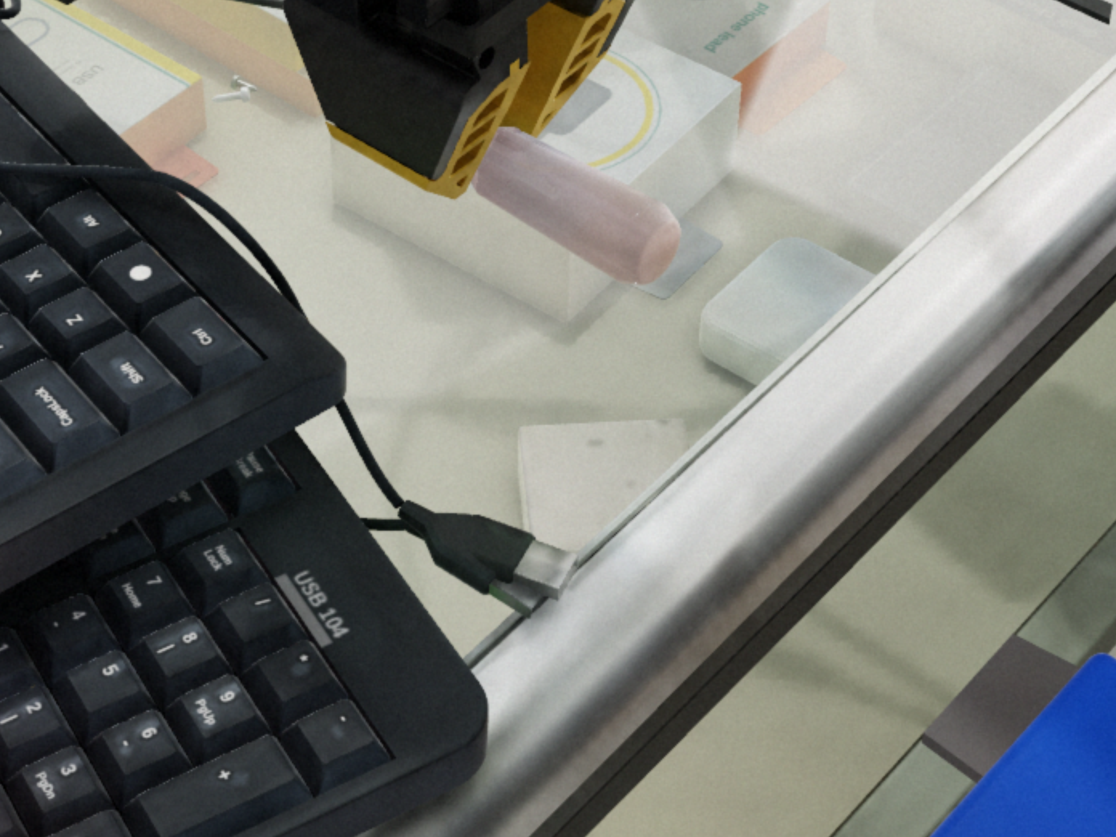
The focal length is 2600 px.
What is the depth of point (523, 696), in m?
0.60
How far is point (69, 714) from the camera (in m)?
0.57
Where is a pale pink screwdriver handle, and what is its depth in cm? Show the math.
Location: (614, 233)
Edge pixels: (558, 245), (598, 170)
Apparent size = √((598 − 558)² + (245 − 170)²) = 85 px
Real size ≈ 2.2 cm
Distance = focal length × real size ÷ apparent size = 2600 × 2.2 ÷ 85 = 67.3 cm
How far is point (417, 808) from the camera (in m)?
0.58
